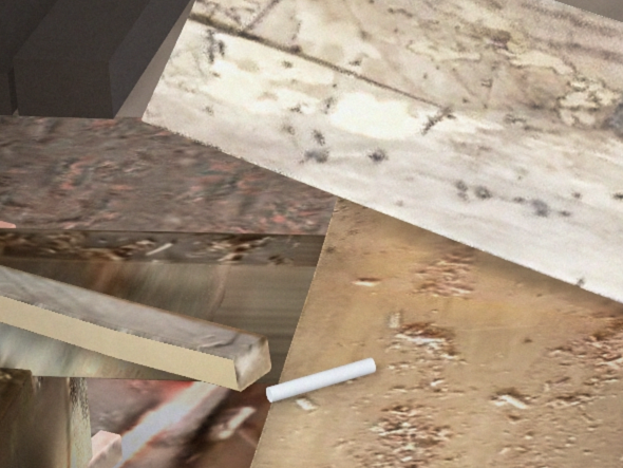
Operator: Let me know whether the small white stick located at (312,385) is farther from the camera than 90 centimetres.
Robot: Yes.
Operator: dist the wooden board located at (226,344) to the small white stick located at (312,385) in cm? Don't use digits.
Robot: Eight centimetres.
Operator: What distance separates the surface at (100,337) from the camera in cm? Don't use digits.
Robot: One hundred forty-six centimetres.
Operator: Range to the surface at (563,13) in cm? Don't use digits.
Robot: One hundred thirty-six centimetres.
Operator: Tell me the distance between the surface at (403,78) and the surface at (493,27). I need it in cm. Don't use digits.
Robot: Six centimetres.
